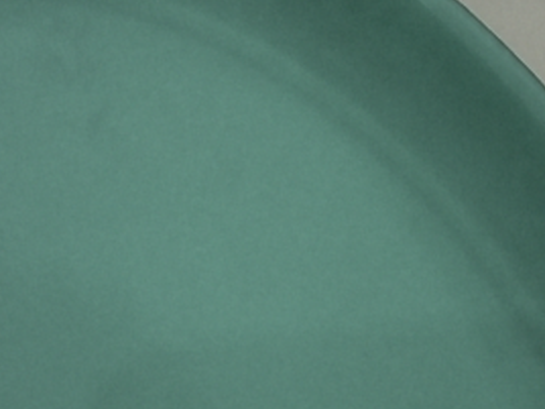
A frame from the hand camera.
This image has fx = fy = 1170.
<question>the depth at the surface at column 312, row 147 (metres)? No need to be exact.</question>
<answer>Approximately 0.13 meters</answer>
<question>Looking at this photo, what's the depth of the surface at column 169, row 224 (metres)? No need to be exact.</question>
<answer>Approximately 0.14 meters</answer>
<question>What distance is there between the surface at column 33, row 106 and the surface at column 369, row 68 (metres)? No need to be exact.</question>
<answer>Approximately 0.04 meters</answer>
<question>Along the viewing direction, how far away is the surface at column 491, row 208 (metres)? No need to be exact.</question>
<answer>Approximately 0.12 meters</answer>
